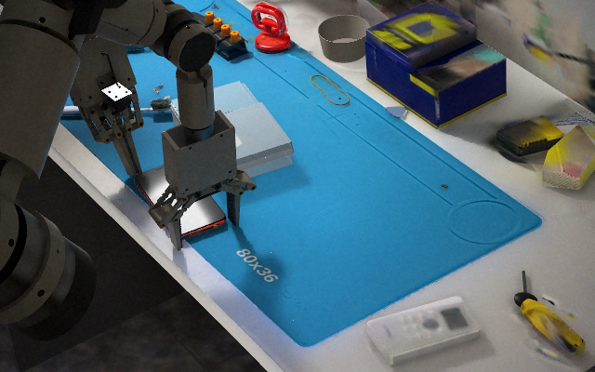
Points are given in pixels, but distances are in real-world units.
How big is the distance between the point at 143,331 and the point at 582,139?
4.543 feet

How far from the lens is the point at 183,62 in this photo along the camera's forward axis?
78.18 inches

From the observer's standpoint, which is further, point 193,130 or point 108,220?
point 108,220

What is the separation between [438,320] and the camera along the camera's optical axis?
80.01 inches

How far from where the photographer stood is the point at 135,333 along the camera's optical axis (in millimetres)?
3425

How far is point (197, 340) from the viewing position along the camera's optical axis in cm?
339.3

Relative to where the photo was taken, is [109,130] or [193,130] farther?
[109,130]

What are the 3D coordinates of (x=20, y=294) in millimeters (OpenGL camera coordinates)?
(-273, -107, -1694)

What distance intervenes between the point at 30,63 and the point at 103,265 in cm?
167.6

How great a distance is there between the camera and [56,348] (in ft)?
11.097

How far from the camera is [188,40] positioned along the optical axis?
1.971m

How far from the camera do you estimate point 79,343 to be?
3.413m

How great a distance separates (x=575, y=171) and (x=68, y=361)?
1.456 m

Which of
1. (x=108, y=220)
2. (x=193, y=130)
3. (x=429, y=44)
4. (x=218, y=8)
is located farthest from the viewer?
(x=108, y=220)

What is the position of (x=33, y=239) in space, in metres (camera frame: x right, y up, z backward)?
(-0.261, -0.053, -1.691)

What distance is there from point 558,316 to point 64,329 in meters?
0.600

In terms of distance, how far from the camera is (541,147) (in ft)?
7.547

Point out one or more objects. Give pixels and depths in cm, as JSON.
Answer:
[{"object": "small rectangular block", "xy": [535, 139], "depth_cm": 229.5}, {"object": "small yellow block", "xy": [562, 168], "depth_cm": 222.9}, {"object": "white remote control", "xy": [407, 338], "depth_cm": 201.1}, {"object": "red suction cup", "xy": [275, 21], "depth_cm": 252.4}, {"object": "short hollow cylinder", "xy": [350, 31], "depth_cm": 255.2}]
